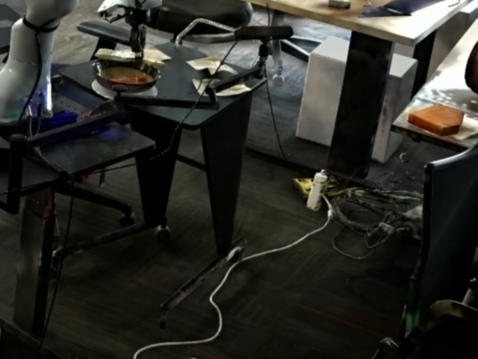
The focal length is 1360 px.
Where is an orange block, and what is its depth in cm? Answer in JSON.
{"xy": [444, 116], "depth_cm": 443.0}
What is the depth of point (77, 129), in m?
3.223
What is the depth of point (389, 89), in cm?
538.2
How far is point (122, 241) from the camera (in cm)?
463.1
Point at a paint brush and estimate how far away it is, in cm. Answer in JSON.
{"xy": [124, 55], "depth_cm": 400.1}
